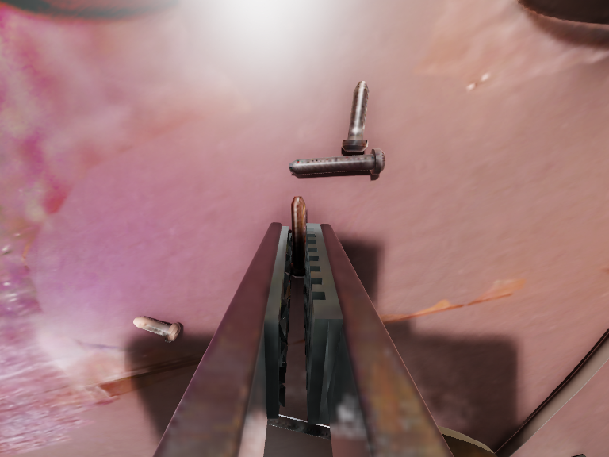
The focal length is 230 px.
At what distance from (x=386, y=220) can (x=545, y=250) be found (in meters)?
0.058

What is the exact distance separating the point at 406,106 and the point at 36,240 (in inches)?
4.58

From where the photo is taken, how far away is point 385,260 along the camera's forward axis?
0.078 m

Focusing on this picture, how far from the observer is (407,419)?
2.1 centimetres

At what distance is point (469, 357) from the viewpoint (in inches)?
3.79

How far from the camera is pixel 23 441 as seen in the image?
0.355 feet

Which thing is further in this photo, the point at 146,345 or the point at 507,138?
the point at 146,345

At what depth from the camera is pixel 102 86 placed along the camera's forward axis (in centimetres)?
5.6

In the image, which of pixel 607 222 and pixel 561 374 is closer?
pixel 607 222

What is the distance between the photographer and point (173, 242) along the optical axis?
0.238 ft

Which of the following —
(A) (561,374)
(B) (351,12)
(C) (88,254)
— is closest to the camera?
(B) (351,12)

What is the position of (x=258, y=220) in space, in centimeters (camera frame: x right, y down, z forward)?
(-1.4, -0.3, 7.1)

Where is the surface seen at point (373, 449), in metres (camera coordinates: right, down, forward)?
(0.006, 0.018, 0.019)

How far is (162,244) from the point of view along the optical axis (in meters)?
0.073

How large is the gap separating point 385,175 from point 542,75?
45mm

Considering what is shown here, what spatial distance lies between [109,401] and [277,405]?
0.364 feet

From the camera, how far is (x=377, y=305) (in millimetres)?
84
